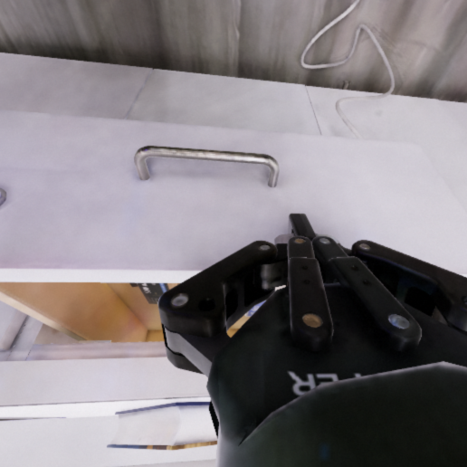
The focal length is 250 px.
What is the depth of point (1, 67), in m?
0.62
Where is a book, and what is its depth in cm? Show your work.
Location: (195, 416)
Edges: (157, 405), (163, 449)
Size in the image = √((163 − 157)² + (449 − 405)²) = 44 px
True size ≈ 5.0 cm
Depth = focal length × true size ÷ size in the image = 250 × 5.0 ÷ 44 = 28.4 cm
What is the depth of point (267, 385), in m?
0.06
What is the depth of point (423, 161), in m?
0.26
